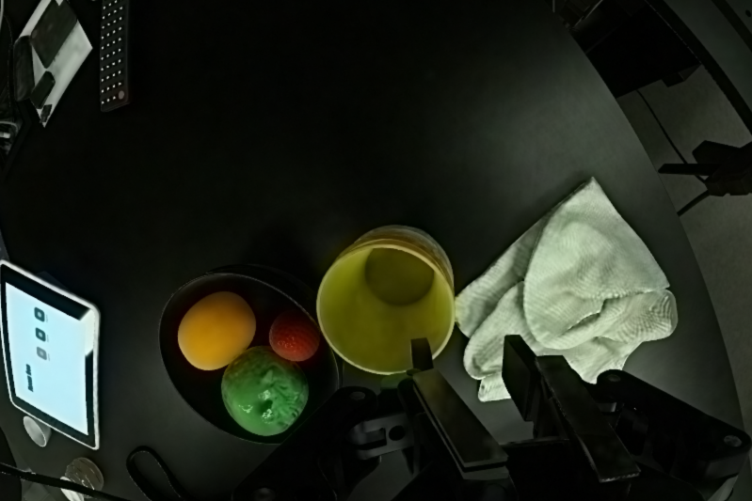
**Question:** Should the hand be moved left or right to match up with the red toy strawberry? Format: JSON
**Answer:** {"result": "left"}

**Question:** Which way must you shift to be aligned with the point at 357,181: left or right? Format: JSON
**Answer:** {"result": "left"}

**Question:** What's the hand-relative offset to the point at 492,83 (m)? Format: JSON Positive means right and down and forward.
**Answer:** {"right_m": 0.054, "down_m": -0.163, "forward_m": 0.183}

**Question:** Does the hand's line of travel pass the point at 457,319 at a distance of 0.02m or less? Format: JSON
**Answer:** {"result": false}

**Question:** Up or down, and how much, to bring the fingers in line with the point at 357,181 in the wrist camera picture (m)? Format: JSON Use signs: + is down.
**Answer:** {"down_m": -0.075}

